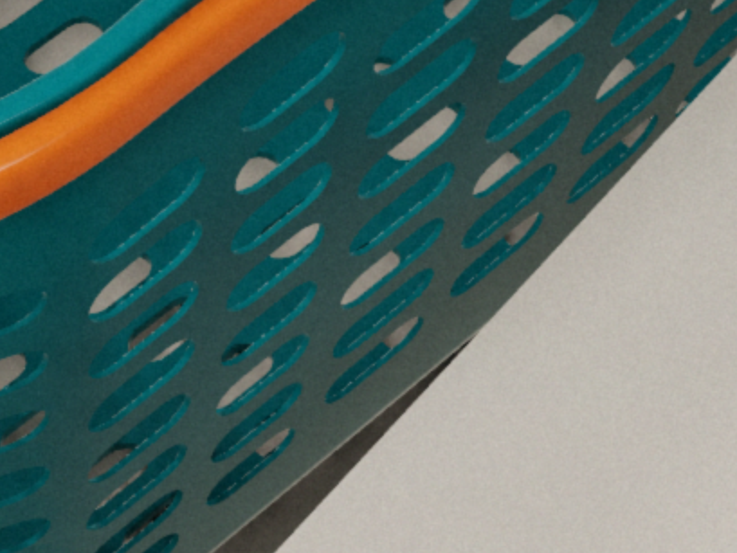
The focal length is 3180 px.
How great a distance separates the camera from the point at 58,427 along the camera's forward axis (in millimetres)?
512

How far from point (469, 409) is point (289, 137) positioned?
22.3cm

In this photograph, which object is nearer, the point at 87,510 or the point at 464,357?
the point at 464,357

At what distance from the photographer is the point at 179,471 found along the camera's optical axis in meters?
0.57

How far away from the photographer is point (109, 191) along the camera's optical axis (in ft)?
1.52

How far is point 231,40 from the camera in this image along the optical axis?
43.6 centimetres

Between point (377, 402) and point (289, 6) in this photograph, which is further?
point (377, 402)

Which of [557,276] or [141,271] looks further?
[141,271]

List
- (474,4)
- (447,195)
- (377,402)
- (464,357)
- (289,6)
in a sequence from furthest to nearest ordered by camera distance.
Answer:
(377,402) → (447,195) → (474,4) → (464,357) → (289,6)

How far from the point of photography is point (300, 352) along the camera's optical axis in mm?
573

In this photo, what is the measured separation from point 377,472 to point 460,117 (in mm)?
104

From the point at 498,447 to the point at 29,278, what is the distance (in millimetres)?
73

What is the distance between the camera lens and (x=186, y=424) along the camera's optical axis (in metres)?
0.55

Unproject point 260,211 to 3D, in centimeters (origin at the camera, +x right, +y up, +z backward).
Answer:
(-2.3, 1.4, -67.6)

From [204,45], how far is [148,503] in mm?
154

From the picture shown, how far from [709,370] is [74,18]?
0.27 m

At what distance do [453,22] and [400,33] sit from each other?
18.6 centimetres

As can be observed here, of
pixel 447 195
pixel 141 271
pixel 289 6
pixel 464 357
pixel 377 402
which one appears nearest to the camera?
pixel 289 6

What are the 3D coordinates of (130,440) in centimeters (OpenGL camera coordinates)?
(-4.8, -3.3, -64.0)

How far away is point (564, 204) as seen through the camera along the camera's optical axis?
630mm

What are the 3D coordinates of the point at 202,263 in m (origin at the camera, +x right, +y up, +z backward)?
(-0.026, 0.002, -0.508)

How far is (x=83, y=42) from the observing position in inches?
27.94

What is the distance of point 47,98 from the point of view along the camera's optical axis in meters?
0.42
